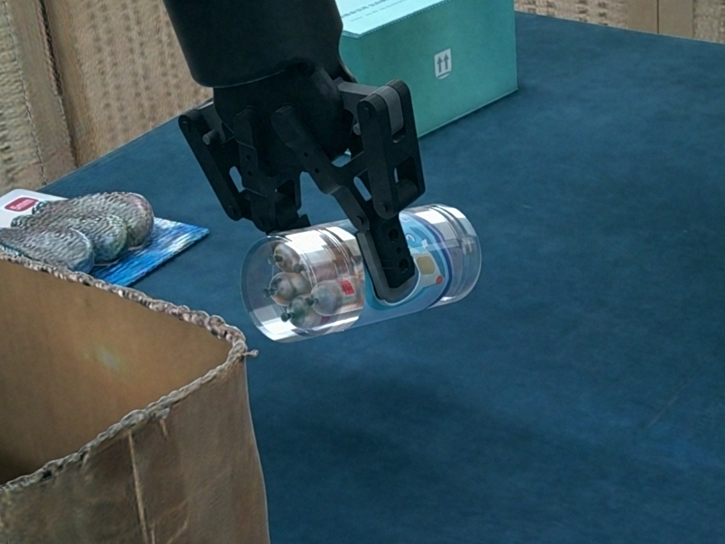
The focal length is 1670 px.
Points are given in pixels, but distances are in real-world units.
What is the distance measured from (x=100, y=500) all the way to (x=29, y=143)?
1.071 metres

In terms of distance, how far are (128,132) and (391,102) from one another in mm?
1040

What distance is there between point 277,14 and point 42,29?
890 mm

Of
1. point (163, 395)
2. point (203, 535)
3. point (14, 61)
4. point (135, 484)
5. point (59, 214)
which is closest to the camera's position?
point (135, 484)

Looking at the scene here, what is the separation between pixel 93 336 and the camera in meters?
0.707

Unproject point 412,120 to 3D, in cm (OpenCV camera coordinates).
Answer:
(2.2, -6.8, 75.6)

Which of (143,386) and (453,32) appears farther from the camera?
(453,32)

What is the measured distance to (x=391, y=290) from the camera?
0.795 m

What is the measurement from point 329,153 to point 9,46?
0.872 meters

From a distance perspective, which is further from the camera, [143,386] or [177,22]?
[177,22]

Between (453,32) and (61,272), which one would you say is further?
(453,32)

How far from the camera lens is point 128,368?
0.701 meters

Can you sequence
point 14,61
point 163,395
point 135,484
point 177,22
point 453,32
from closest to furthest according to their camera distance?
point 135,484 < point 163,395 < point 177,22 < point 453,32 < point 14,61

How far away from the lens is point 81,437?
741mm

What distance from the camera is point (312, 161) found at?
0.771m

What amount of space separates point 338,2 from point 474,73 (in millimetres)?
115

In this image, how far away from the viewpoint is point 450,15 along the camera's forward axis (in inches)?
46.93

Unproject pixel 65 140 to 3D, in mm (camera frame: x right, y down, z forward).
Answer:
(-290, -129, 1630)

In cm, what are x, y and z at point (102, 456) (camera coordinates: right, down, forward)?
(-9.1, 6.4, 58.4)

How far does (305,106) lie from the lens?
0.765 meters

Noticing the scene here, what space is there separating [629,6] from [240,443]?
119.0 centimetres

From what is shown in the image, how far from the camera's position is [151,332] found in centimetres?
67.9

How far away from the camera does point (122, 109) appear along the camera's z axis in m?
1.732
